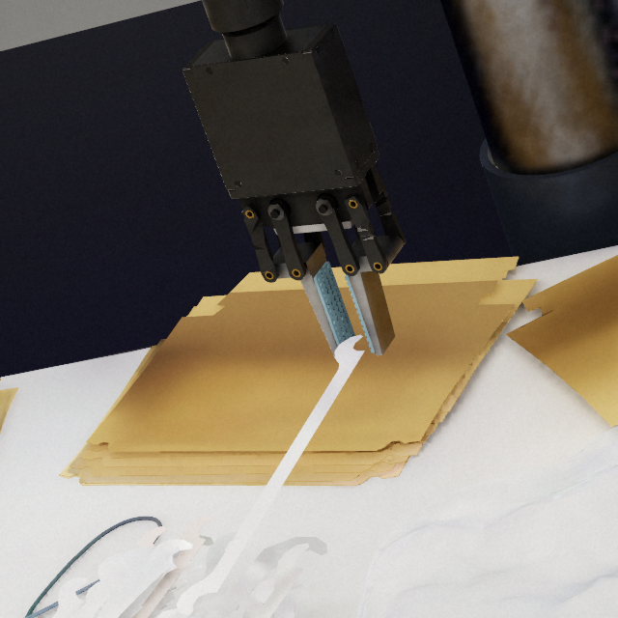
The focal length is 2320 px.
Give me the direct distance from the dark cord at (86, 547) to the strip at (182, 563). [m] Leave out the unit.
0.22

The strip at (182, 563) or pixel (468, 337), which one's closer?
strip at (182, 563)

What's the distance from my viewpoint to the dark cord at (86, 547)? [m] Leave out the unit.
1.68

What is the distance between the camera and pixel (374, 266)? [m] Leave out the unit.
1.46

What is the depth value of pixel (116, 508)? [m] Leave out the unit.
1.72

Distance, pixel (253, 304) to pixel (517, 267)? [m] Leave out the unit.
0.23

